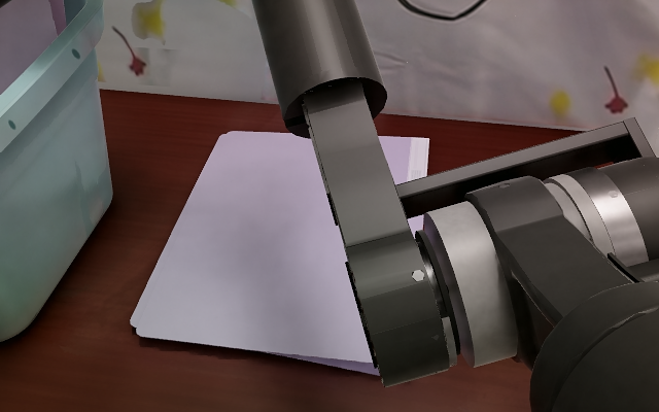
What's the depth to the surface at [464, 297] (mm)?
About 302 mm.
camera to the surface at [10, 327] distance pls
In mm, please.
About 604 mm.
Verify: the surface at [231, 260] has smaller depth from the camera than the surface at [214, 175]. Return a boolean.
True
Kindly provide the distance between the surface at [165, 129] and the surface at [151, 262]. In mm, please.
About 223 mm.
